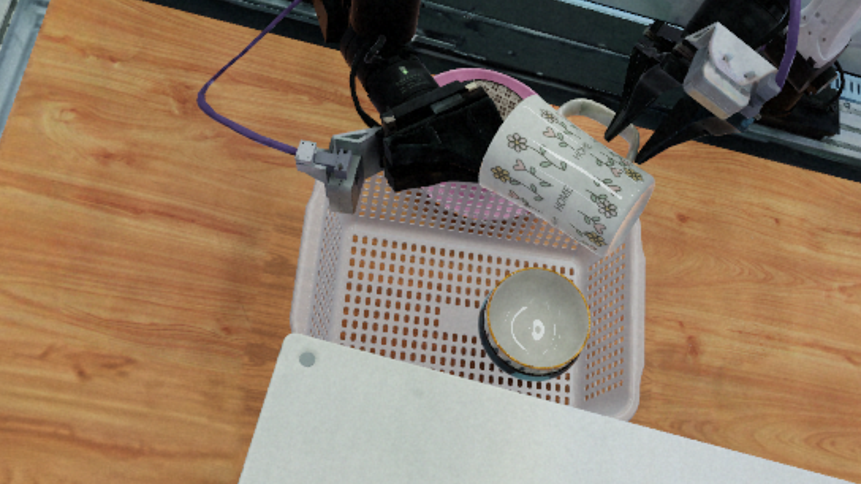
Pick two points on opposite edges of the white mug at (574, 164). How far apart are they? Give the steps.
Actual size ≈ 13.7 cm
Edge pixels: (503, 122), (645, 206)
Apparent size = sqrt((645 - 503)^2 + (206 - 122)^2) = 165 px
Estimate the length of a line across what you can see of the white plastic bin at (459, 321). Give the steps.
Actual size ≈ 35.6 cm
Edge pixels: (299, 247), (644, 322)
Apparent size = sqrt((644 - 299)^2 + (322 - 247)^2) = 353 px
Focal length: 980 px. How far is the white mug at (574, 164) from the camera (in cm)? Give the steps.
Distance from the camera = focal length * actual size / apparent size = 980 * 13.7 / 165 = 81.4 cm
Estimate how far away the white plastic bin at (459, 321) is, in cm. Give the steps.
Distance from the camera = focal length * actual size / apparent size = 980 * 35.6 / 353 = 98.8 cm
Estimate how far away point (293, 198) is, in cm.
108.4
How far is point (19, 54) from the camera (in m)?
1.058
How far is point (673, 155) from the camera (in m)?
1.245
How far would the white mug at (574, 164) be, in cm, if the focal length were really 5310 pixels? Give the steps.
Distance from the camera = focal length * actual size / apparent size = 5310 * 13.7 / 165 = 440.9 cm
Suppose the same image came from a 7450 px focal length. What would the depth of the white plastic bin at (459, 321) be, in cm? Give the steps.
Distance from the camera = focal length * actual size / apparent size = 7450 * 35.6 / 353 = 751.3 cm
